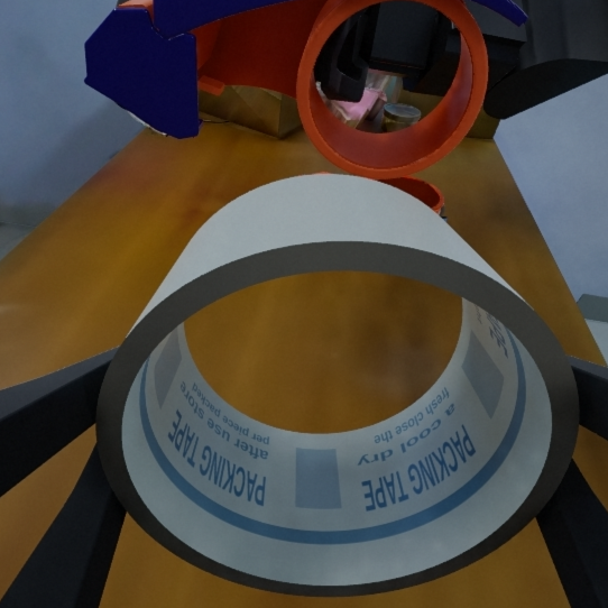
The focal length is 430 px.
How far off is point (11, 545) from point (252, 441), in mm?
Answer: about 201mm
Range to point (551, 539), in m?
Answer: about 0.086m
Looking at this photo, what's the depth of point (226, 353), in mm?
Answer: about 343mm
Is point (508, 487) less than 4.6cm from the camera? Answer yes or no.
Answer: no
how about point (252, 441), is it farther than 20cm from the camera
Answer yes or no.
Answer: no
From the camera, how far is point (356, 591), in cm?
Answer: about 9.8cm
